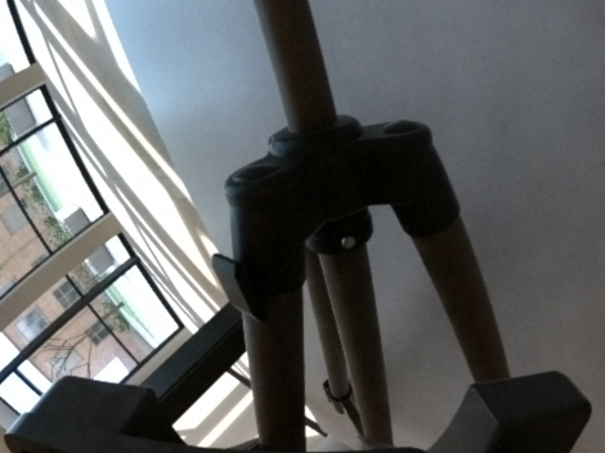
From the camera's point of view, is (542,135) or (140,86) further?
(140,86)

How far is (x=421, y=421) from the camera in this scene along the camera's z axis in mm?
303

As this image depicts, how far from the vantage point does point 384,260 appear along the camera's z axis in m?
0.21

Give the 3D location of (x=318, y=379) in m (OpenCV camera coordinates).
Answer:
(0.020, 0.192, 0.411)

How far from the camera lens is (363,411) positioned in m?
0.16

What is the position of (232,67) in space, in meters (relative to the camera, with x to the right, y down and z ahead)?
(-0.042, -0.098, 0.196)

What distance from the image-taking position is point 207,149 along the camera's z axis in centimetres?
26.7

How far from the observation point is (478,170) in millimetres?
137

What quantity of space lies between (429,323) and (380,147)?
0.16 meters

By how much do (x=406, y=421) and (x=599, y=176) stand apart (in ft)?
1.06

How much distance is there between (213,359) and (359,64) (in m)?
0.50

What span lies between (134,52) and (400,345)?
1.078 ft

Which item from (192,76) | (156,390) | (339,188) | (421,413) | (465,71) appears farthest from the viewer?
(156,390)

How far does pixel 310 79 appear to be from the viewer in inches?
3.56

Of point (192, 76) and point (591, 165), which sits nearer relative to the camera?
point (591, 165)

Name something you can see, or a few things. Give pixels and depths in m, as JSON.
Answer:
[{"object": "tripod", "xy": [328, 179], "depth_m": 0.094}]

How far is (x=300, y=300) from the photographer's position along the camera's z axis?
0.10 meters

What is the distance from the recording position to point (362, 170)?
0.10 meters
